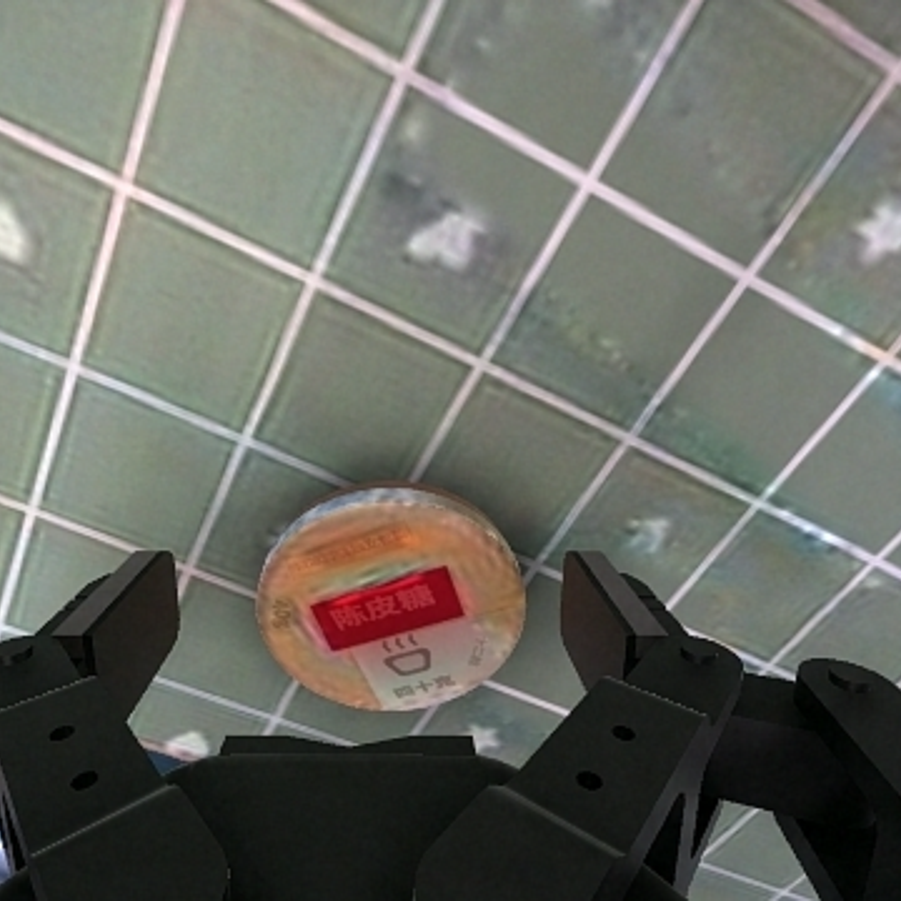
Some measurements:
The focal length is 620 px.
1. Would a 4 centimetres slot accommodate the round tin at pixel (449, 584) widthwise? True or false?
false
